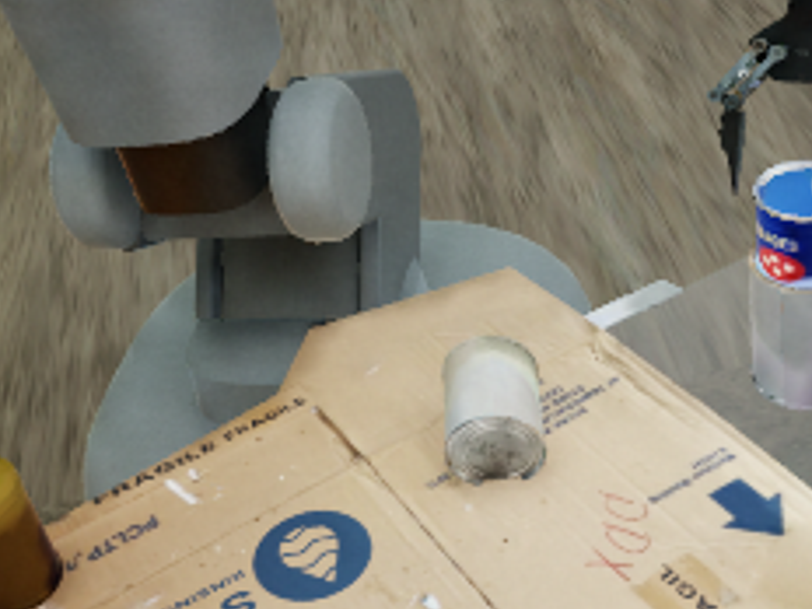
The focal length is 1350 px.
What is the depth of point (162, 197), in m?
1.189
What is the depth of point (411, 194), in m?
1.457
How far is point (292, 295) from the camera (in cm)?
139.6
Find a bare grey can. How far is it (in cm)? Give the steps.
Location: (495, 390)
Edges: (490, 336), (496, 478)
Size in pixels = sqrt((496 - 490)^2 + (478 - 336)^2) = 142 px
True size ≈ 11.0 cm
Distance = focal length * true size / size in pixels = 1350 * 11.0 / 142 = 104.6 cm
